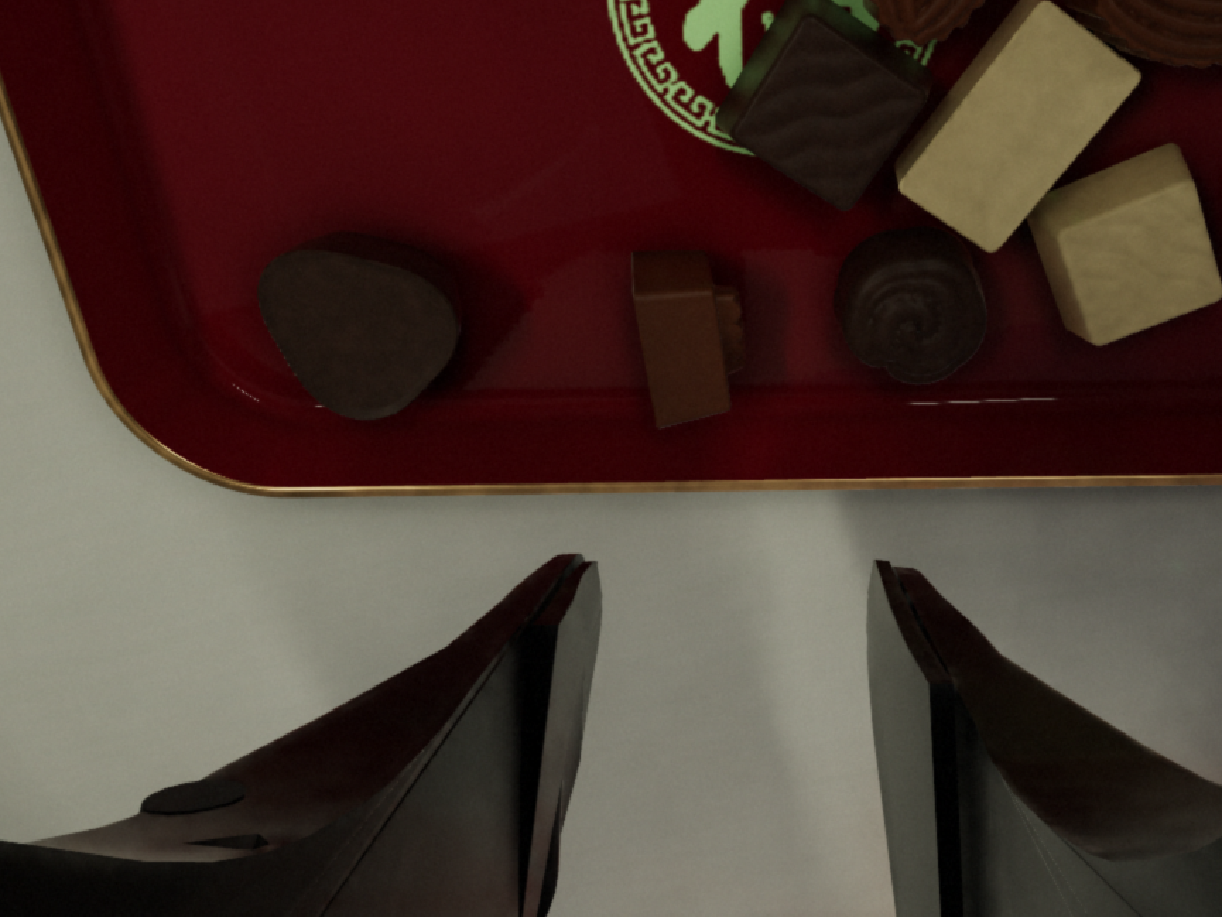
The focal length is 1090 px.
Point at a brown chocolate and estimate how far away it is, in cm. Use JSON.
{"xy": [698, 345], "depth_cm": 18.5}
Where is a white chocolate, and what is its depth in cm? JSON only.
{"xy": [1037, 115], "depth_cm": 17.5}
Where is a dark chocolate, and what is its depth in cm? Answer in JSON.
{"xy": [811, 54], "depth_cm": 17.0}
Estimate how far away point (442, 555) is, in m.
0.24
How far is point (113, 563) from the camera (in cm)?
23.7
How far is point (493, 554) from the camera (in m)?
0.24
